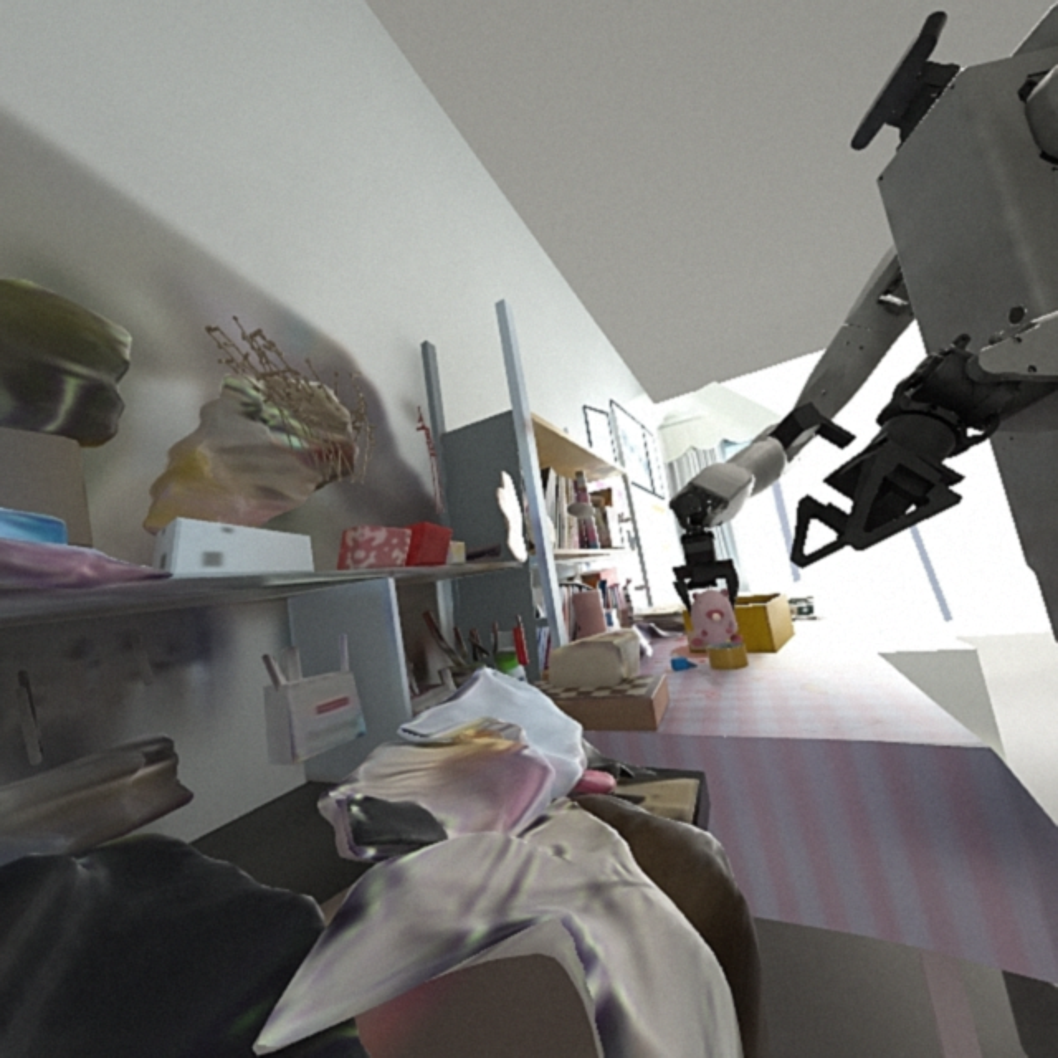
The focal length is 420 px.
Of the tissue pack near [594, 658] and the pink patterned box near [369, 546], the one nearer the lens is the pink patterned box.
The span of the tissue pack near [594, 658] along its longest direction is 17 centimetres.
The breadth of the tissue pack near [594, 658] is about 9 centimetres.
